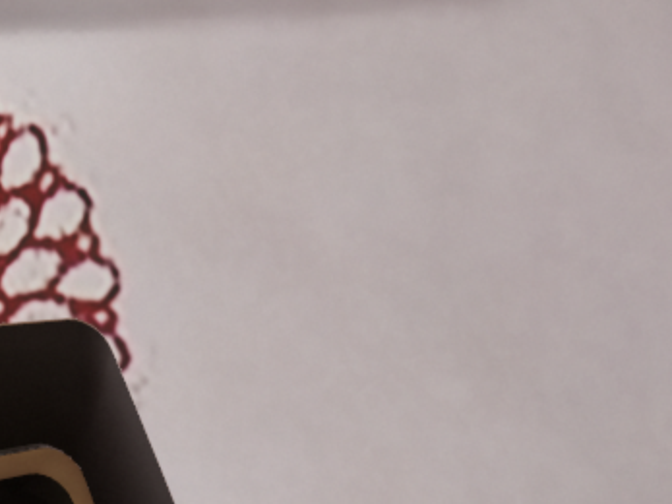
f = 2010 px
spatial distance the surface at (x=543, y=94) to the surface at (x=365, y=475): 126 mm
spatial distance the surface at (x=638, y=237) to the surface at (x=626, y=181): 15 mm
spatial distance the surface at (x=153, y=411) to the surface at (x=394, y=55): 141 mm
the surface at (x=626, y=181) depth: 538 mm
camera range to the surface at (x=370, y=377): 586 mm
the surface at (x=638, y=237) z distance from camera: 539 mm
